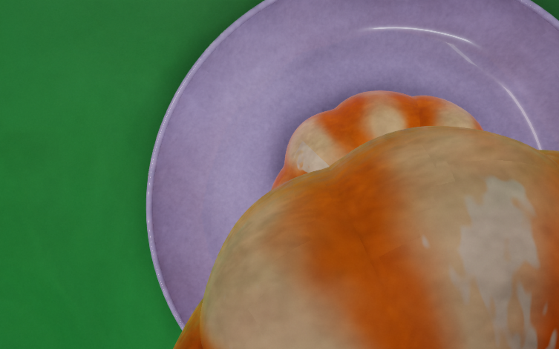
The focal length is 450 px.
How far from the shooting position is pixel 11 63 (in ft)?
0.727

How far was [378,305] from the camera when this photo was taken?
0.199 ft

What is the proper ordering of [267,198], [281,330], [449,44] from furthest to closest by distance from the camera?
1. [449,44]
2. [267,198]
3. [281,330]

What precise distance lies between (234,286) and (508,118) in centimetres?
17.6

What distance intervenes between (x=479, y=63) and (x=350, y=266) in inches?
6.51

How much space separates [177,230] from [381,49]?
12.3cm

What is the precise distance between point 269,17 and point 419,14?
0.063 metres

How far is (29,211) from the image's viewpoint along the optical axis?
0.742ft

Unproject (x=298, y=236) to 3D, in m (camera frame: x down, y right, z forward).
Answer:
(0.009, 0.003, 0.068)

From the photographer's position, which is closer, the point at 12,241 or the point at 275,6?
the point at 275,6

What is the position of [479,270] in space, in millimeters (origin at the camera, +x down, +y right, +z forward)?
(12, 26, 57)

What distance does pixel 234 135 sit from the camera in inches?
8.18

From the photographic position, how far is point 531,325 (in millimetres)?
59

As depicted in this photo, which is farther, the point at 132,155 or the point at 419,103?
the point at 132,155

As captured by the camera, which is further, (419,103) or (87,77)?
(87,77)

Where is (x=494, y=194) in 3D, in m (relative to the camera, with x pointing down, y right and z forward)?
(0.003, 0.029, 0.060)

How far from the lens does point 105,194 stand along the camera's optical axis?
8.84 inches

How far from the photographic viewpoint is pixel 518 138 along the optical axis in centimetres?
20.1

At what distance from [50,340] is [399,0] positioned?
0.239 metres

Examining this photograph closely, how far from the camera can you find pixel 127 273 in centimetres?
23.0

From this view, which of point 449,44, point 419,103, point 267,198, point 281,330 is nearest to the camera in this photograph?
point 281,330

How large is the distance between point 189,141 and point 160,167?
0.058ft

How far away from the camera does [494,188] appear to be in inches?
2.40
